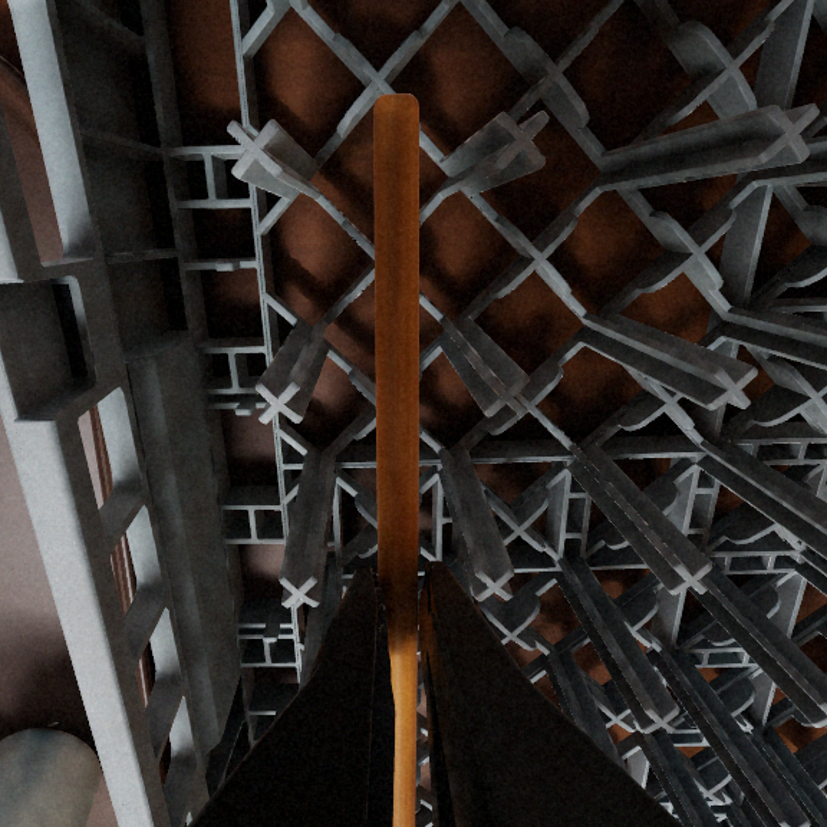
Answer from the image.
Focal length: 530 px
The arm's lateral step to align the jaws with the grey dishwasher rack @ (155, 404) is 3 inches to the left.
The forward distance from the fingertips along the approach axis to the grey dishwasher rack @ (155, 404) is 3 inches.
